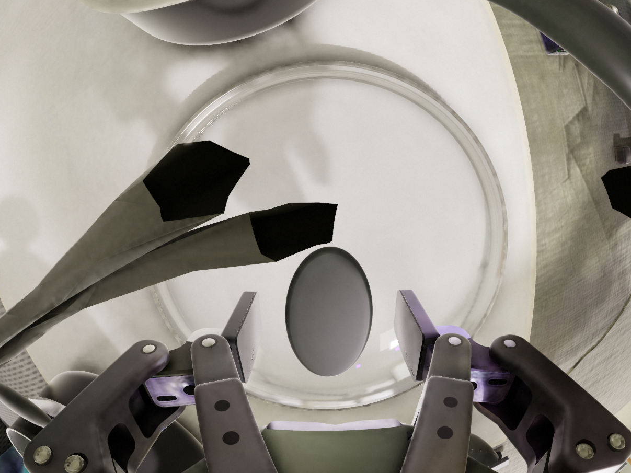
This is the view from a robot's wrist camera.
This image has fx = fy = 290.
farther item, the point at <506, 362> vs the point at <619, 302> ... The point at <619, 302>.
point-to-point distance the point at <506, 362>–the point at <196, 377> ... 87 mm.
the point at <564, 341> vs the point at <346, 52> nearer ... The point at <346, 52>.
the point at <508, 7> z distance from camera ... 64 mm.
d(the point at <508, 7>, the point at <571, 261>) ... 934 mm.
